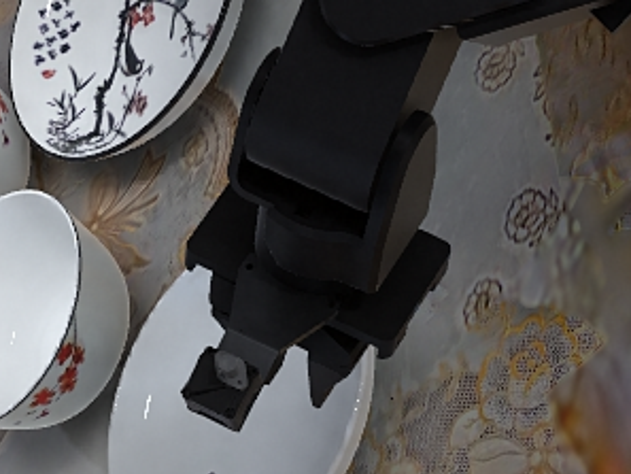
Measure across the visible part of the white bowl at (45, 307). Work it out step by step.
True size ≈ 12.9 cm
Opposite edges: (22, 191), (22, 428)
Size in pixels = 428 - 191 = 237 px
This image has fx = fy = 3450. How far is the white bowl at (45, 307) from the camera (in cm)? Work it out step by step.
Depth = focal length * true size / size in pixels = 3450 * 12.9 / 237 = 187.8 cm
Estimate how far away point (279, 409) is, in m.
1.71
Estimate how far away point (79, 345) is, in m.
1.76
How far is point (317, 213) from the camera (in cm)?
145.6
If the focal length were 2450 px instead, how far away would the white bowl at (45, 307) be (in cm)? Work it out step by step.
Depth = focal length * true size / size in pixels = 2450 * 12.9 / 237 = 133.4 cm
